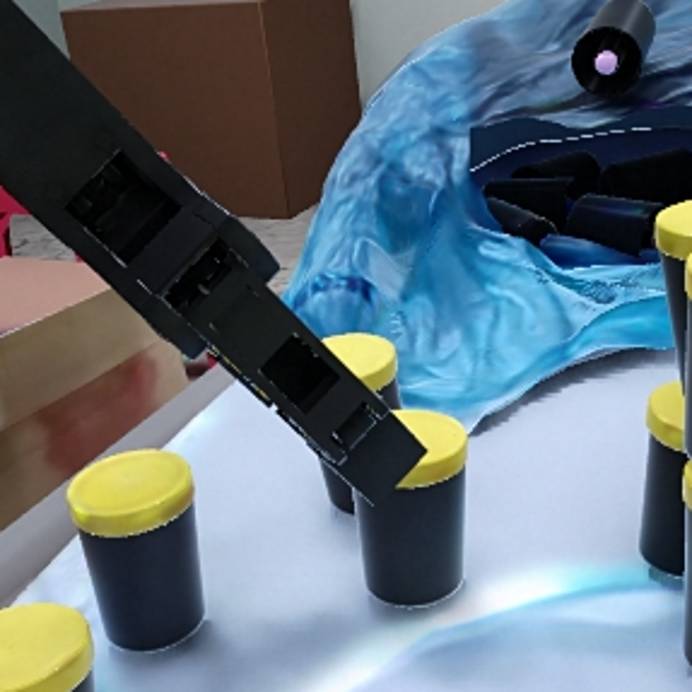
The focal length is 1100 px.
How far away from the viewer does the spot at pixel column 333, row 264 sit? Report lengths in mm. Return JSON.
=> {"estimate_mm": 435}
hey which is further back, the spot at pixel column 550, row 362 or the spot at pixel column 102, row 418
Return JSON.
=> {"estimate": "spot at pixel column 102, row 418"}
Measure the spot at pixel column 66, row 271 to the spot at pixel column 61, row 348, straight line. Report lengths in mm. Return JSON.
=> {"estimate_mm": 386}
